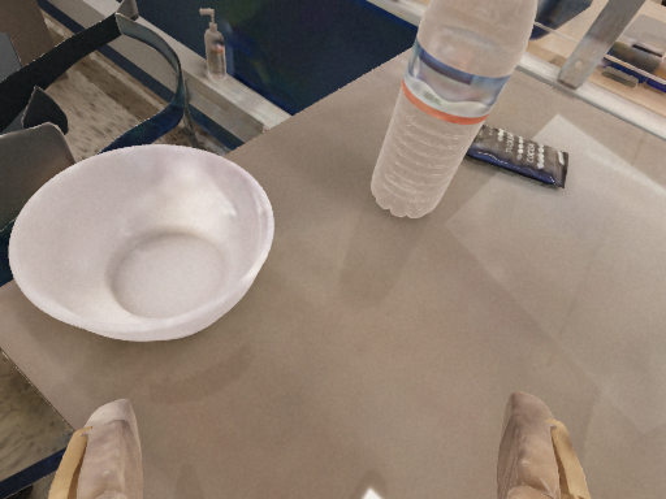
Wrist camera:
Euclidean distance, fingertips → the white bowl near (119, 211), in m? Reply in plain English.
From the fingertips, the distance to the white bowl comes to 0.190 metres.

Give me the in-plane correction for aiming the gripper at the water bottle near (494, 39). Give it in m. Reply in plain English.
To aim the arm at the water bottle near (494, 39), jog it 0.090 metres right and 0.137 metres up.

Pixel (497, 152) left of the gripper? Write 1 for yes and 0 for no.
0

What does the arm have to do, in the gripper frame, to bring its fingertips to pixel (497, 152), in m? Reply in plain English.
The hand-frame displacement from the fingertips to pixel (497, 152) is 0.171 metres right, 0.059 metres up and 0.277 metres forward.

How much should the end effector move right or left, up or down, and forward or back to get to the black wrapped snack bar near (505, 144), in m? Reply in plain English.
The fingertips will meet the black wrapped snack bar after a gripper-frame move of 0.183 metres right, 0.065 metres up and 0.290 metres forward.

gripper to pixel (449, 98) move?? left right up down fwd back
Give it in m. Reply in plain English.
The displacement from the fingertips to pixel (449, 98) in the end-effector frame is 0.074 metres right, 0.108 metres up and 0.132 metres forward.

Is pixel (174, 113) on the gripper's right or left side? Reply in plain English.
Compared with the jaws, pixel (174, 113) is off to the left.

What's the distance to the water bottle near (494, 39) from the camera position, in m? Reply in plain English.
The camera sees the water bottle near (494, 39) at a depth of 0.199 metres.

